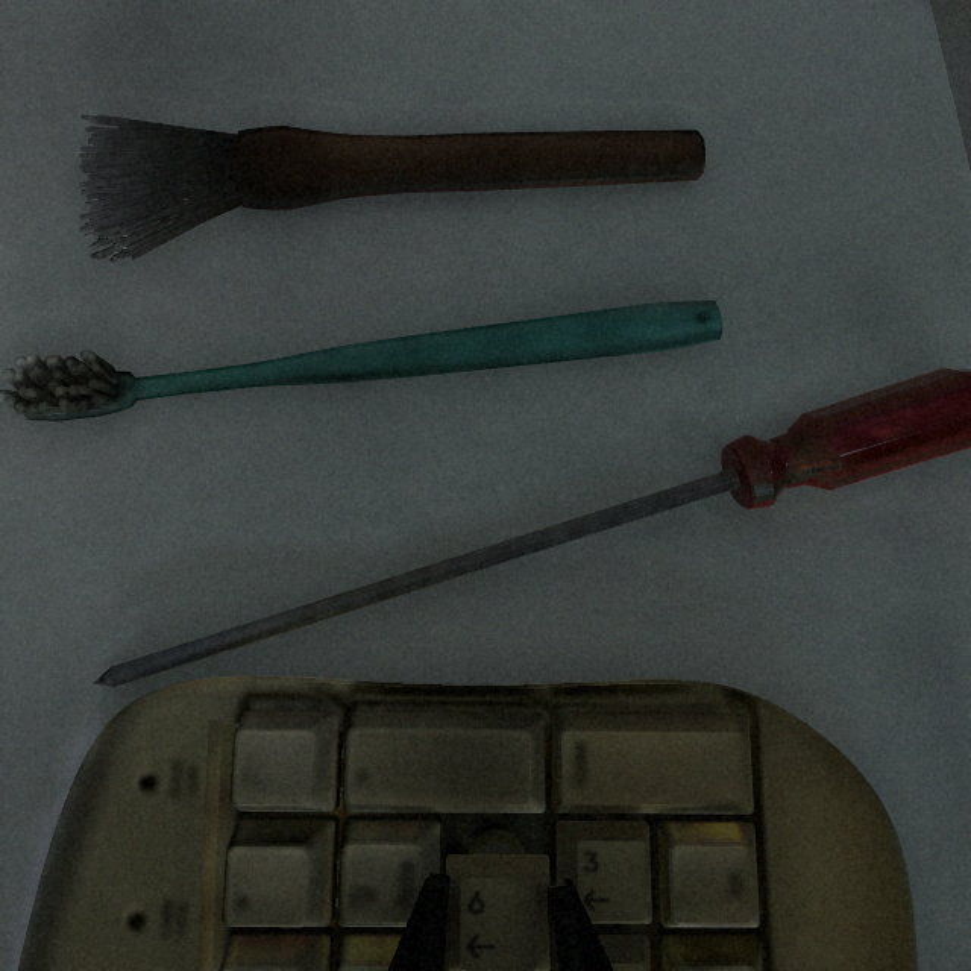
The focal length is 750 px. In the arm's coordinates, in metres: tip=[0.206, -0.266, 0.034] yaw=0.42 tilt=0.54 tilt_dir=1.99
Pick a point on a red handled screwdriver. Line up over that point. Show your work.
Red handled screwdriver: at (938, 401)
Going straight down, the gripper lands at: (496, 848)
Gap right in the image ≈ 0.093 m
Gap up in the image ≈ 0.088 m
Image right, in the arm's axes = (cos(yaw), sin(yaw)) = (cos(0.42), sin(0.42)) = (0.913, 0.408)
Image up, in the arm's axes = (-sin(yaw), cos(yaw)) = (-0.408, 0.913)
Move = gap right × image right + gap up × image up = 0.093 × (0.913, 0.408) + 0.088 × (-0.408, 0.913) = (0.049, 0.118) m
Target = tip + move = (0.206, -0.266) + (0.049, 0.118) = (0.255, -0.148) m
Distance to move = √(0.049² + 0.118²) = 0.128 m
Lined up already (within 0.02 m)? 0.128 ≥ 0.02, so no
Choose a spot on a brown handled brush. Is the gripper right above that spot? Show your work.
Brown handled brush: at (184, 170)
Going straight down, the gripper lands at: (496, 848)
Gap right in the image ≈ -0.074 m
Gap up in the image ≈ 0.147 m
Image right, in the arm's axes = (cos(yaw), sin(yaw)) = (cos(0.42), sin(0.42)) = (0.913, 0.408)
Image up, in the arm's axes = (-sin(yaw), cos(yaw)) = (-0.408, 0.913)
Move = gap right × image right + gap up × image up = -0.074 × (0.913, 0.408) + 0.147 × (-0.408, 0.913) = (-0.128, 0.104) m
Target = tip + move = (0.206, -0.266) + (-0.128, 0.104) = (0.078, -0.162) m
Distance to move = √((-0.128)² + 0.104²) = 0.165 m
Lined up (within 0.02 m)? 0.165 ≥ 0.02, so no
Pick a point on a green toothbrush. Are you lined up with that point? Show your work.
Green toothbrush: at (72, 395)
Going straight down, the gripper lands at: (496, 848)
Gap right in the image ≈ -0.093 m
Gap up in the image ≈ 0.091 m
Image right, in the arm's axes = (cos(yaw), sin(yaw)) = (cos(0.42), sin(0.42)) = (0.913, 0.408)
Image up, in the arm's axes = (-sin(yaw), cos(yaw)) = (-0.408, 0.913)
Move = gap right × image right + gap up × image up = -0.093 × (0.913, 0.408) + 0.091 × (-0.408, 0.913) = (-0.122, 0.045) m
Target = tip + move = (0.206, -0.266) + (-0.122, 0.045) = (0.084, -0.221) m
Distance to move = √((-0.122)² + 0.045²) = 0.130 m
Lined up (within 0.02 m)? 0.130 ≥ 0.02, so no
